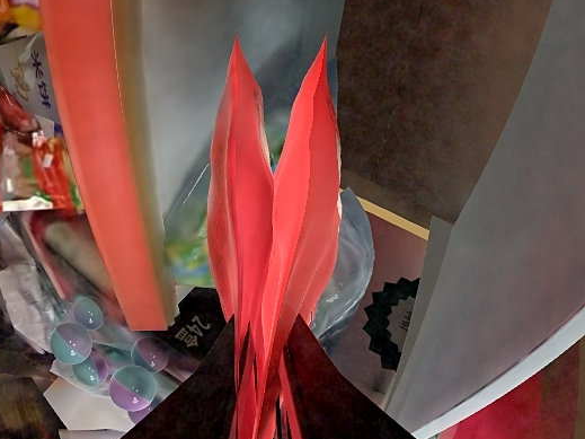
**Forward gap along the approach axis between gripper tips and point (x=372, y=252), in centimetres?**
20.7 cm

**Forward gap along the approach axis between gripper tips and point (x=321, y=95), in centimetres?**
6.7 cm

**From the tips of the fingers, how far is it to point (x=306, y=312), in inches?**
0.5 in

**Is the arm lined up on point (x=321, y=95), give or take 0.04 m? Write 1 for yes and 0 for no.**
0

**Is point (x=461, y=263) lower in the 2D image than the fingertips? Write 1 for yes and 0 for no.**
0

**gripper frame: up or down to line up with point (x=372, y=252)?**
down

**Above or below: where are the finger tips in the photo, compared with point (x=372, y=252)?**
below

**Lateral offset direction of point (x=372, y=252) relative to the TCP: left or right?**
right

